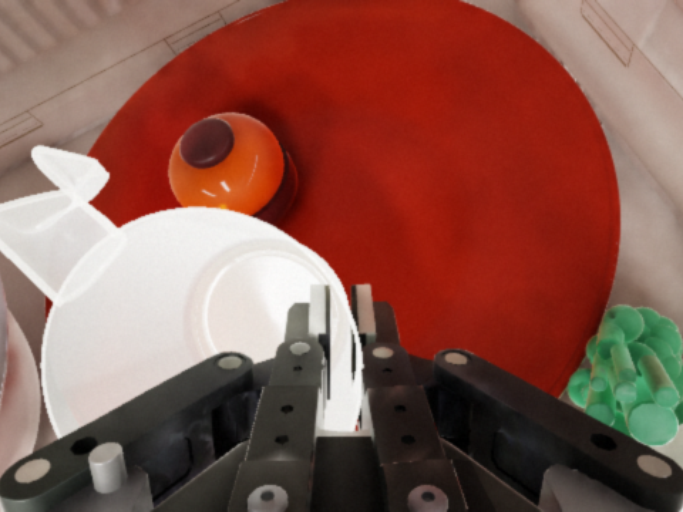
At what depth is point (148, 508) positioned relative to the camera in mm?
106

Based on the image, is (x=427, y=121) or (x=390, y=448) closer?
(x=390, y=448)

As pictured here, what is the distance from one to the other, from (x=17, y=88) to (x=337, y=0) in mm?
183

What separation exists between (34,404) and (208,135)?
5.53 inches

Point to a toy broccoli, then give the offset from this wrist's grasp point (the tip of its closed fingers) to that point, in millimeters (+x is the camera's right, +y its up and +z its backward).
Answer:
[646, 343], offset (102, -12, 1)

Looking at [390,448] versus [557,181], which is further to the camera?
[557,181]

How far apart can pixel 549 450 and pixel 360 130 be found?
0.202 m

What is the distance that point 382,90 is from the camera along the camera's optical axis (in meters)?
0.284

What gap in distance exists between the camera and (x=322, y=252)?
0.261m

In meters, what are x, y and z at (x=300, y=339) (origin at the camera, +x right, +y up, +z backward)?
(-0.011, -0.022, -0.148)

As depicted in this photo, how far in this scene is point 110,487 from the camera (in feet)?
0.334

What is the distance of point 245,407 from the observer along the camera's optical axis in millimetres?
135

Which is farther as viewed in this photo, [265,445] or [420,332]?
[420,332]

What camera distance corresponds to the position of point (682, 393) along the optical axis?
18.1 cm

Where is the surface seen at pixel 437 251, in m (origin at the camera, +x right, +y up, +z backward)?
(0.042, 0.002, -0.246)

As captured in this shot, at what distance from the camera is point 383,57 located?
0.924ft

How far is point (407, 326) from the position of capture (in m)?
0.236

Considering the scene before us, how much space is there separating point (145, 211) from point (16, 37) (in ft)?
0.364
